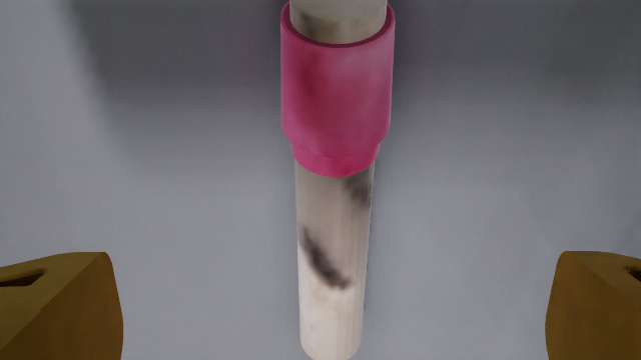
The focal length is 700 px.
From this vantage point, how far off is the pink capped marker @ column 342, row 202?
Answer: It's roughly 124 millimetres from the lens.
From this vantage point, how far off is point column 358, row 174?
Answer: It's roughly 120 millimetres from the lens.
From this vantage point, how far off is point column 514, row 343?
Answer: It's roughly 187 millimetres from the lens.
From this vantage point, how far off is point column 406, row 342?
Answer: It's roughly 187 millimetres from the lens.
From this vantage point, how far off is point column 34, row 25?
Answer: It's roughly 113 millimetres from the lens.
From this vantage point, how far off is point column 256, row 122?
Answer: It's roughly 128 millimetres from the lens.
